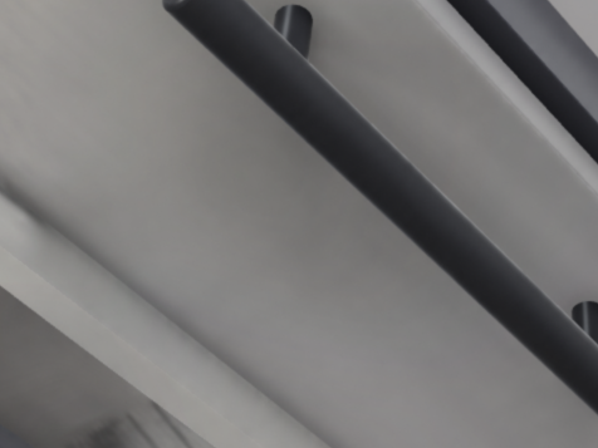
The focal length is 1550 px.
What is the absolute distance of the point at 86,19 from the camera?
0.32 meters

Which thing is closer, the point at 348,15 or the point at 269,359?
the point at 348,15

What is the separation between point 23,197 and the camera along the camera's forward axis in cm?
36.2

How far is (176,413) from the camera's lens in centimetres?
39.6

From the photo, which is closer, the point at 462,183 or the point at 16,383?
the point at 462,183

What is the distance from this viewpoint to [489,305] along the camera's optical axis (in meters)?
0.34

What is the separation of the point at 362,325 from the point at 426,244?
0.207ft

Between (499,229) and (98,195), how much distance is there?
0.09m

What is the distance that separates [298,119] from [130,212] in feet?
0.24

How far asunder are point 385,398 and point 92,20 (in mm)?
136

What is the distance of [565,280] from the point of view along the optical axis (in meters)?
0.37

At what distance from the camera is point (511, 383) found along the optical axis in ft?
1.30

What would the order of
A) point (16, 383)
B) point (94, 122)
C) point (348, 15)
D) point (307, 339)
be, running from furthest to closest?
point (16, 383) > point (307, 339) > point (94, 122) > point (348, 15)

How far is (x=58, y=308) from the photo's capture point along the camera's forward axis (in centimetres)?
37.1

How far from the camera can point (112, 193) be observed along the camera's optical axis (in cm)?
35.9

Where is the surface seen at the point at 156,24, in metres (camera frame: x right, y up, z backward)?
(-0.030, 0.042, -0.323)

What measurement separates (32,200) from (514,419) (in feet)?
0.46

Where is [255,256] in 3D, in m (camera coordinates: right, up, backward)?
(-0.010, -0.008, -0.370)

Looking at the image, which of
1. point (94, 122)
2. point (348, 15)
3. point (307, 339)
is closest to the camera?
point (348, 15)

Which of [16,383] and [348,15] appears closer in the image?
[348,15]

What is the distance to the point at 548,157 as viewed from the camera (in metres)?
0.34

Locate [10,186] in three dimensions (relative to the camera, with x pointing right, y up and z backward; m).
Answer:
(-0.067, 0.009, -0.359)

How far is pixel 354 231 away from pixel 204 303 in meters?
0.05
